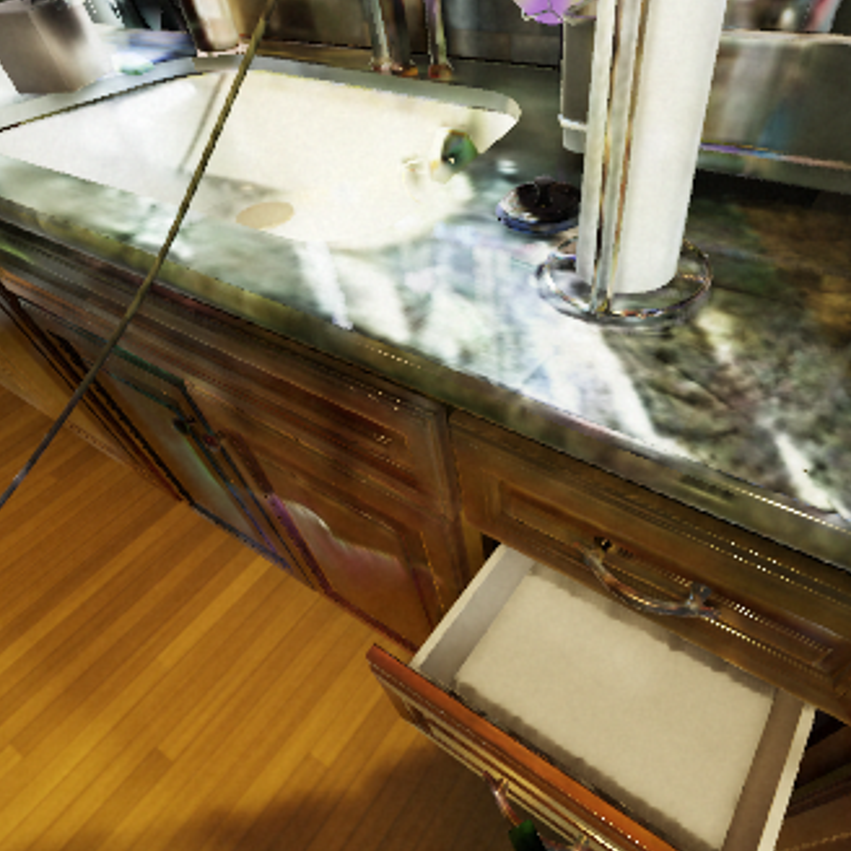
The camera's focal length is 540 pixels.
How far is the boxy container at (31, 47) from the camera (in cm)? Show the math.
Real size ≈ 15.2 cm
Edge pixels: (0, 64), (88, 17)
Size in the image = √((88 − 0)² + (64 − 17)²) = 100 px
Depth = focal length × real size / size in the image = 540 × 15.2 / 100 = 82.1 cm
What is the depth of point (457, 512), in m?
0.535
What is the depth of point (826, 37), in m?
0.375
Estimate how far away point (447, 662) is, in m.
0.541
